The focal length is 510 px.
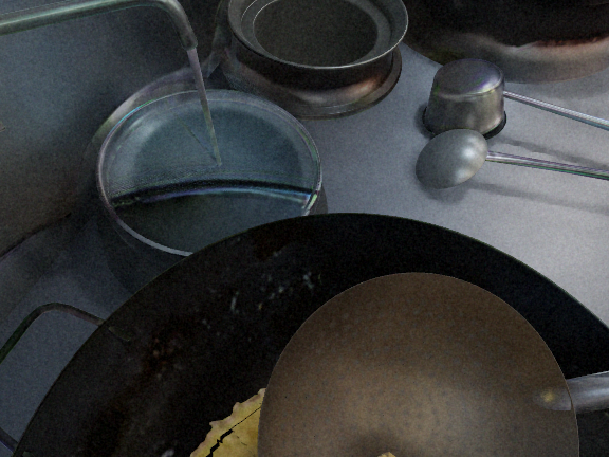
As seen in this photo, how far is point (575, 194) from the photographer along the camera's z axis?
3.062 ft

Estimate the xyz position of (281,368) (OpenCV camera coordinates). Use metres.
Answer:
(-0.019, 0.116, 0.424)

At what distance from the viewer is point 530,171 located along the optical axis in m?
0.956

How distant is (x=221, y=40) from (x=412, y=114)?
421mm

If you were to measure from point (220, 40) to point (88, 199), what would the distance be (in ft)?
1.488

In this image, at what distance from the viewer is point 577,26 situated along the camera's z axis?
1048 millimetres

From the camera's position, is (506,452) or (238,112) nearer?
(506,452)

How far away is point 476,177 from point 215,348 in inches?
24.23

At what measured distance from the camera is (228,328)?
0.529m

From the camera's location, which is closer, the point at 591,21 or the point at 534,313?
the point at 534,313

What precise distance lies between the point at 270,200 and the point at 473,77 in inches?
17.73

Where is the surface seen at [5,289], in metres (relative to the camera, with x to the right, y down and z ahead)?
(-0.430, 0.088, 0.716)

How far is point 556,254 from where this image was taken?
858mm

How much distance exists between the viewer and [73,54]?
0.715 metres

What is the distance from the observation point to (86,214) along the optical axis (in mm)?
826

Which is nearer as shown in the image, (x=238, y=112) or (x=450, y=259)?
(x=450, y=259)

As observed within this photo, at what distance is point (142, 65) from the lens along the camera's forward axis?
854mm
